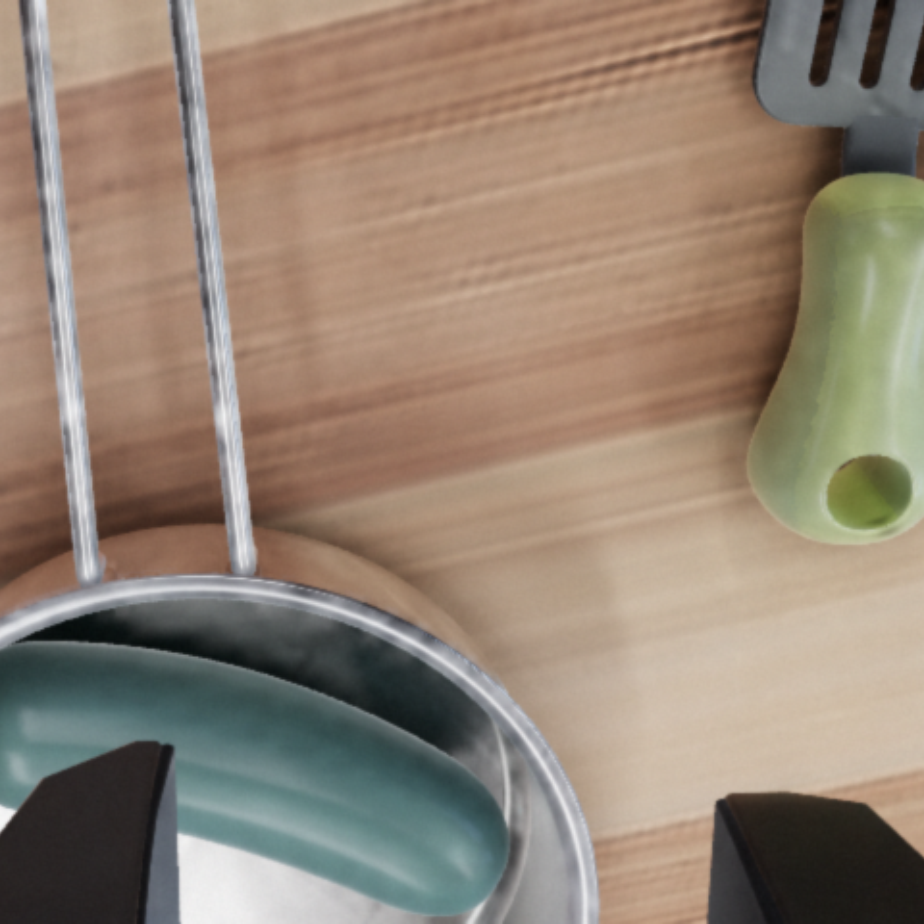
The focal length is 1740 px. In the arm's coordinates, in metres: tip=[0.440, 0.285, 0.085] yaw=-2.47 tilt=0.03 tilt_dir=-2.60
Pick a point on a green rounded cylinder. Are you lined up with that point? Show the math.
Green rounded cylinder: pixel (43, 701)
Spot straight below the gripper: (384, 492)
Gap right in the image ≈ -0.043 m
Gap up in the image ≈ -0.017 m
Image right, in the arm's axes = (cos(yaw), sin(yaw)) = (cos(-2.47), sin(-2.47)) = (-0.783, -0.622)
Image up, in the arm's axes = (-sin(yaw), cos(yaw)) = (0.622, -0.783)
Move = gap right * image right + gap up * image up = -0.043 * (-0.783, -0.622) + (-0.017) * (0.622, -0.783) = (0.023, 0.040) m
Target = tip + move = (0.440, 0.285) + (0.023, 0.040) = (0.463, 0.325) m
Distance to move = sqrt(0.023^2 + 0.040^2) = 0.046 m
Lined up (within 0.02 m)? 0.046 >= 0.02, so no
